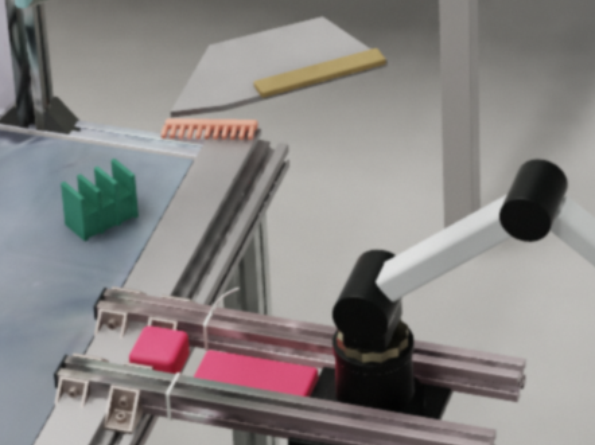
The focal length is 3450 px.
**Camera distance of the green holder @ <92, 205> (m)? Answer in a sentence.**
Its depth is about 3.36 m.

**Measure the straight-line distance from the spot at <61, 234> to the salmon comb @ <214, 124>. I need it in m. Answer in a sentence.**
It comes to 0.22 m.

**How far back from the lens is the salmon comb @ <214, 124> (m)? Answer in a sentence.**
The salmon comb @ <214, 124> sits about 3.49 m away.

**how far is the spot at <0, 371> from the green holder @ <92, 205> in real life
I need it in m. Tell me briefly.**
0.23 m

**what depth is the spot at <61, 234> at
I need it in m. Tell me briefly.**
3.37 m, roughly.

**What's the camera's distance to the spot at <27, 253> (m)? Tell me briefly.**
3.35 m or so.

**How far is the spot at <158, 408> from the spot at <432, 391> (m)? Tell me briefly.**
approx 0.25 m

